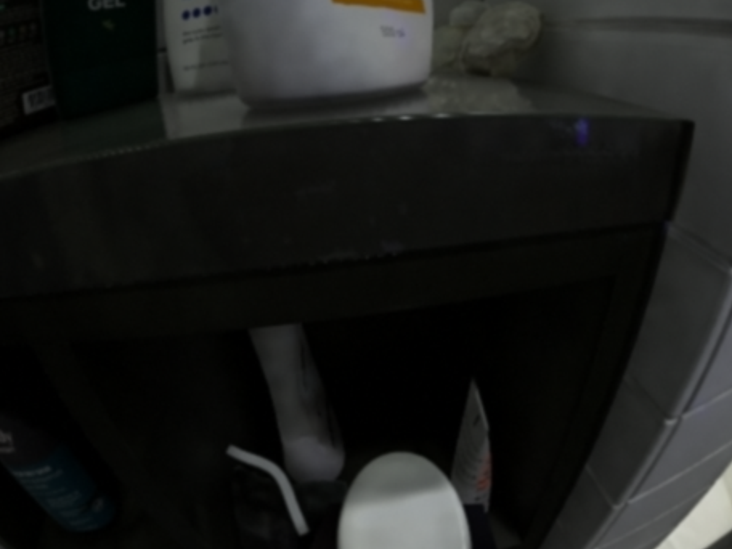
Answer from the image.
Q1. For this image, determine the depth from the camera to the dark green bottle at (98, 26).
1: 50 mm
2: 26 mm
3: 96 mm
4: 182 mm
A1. 4

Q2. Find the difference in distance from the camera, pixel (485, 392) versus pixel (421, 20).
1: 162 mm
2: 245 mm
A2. 1

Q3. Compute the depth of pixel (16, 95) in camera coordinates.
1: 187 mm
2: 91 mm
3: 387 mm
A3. 1

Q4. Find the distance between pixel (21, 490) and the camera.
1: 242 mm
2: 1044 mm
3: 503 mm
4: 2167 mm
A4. 1

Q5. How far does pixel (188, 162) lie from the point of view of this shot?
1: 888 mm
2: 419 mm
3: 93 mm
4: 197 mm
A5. 3

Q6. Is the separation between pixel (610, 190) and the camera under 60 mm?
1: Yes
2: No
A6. 2

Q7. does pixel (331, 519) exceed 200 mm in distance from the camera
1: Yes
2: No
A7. 2

